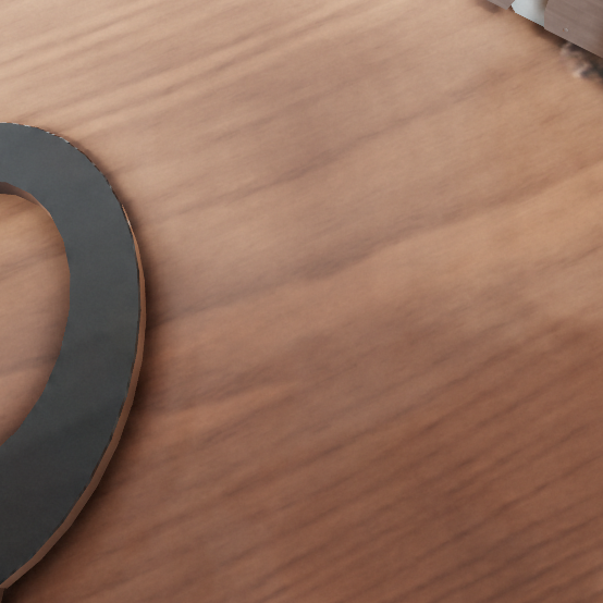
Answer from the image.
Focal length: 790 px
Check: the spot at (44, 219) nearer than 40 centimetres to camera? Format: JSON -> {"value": true}
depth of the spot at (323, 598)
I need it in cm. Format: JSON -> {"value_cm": 15.3}
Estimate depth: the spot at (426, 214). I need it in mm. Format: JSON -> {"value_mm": 183}
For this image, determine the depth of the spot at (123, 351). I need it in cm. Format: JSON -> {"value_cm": 16.5}
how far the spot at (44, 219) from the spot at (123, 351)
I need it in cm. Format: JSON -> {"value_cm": 4.4}
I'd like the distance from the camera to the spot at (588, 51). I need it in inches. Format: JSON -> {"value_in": 7.8}
